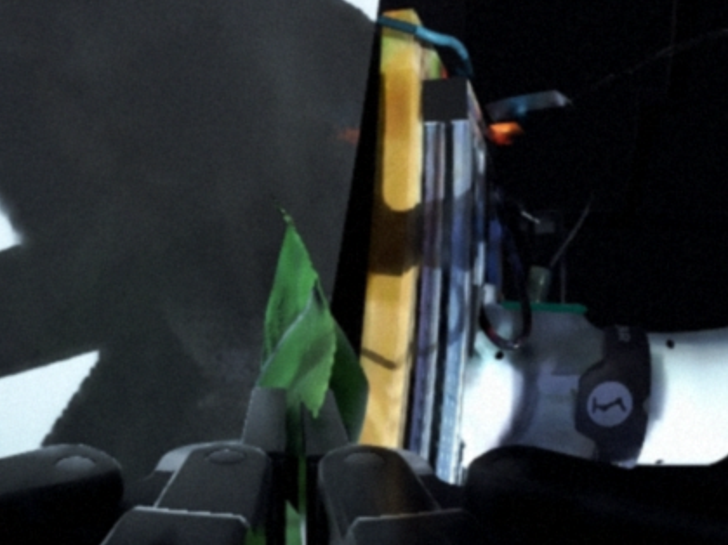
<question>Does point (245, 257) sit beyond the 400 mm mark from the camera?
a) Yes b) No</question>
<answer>b</answer>
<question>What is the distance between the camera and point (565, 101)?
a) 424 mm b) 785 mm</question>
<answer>a</answer>
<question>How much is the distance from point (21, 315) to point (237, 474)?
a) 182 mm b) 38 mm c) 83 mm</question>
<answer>c</answer>
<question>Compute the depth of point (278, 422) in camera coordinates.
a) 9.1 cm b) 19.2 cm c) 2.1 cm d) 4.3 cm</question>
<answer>a</answer>
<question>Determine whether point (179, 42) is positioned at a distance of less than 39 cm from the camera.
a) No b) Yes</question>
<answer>b</answer>
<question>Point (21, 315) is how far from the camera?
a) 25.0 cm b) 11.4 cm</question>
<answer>b</answer>
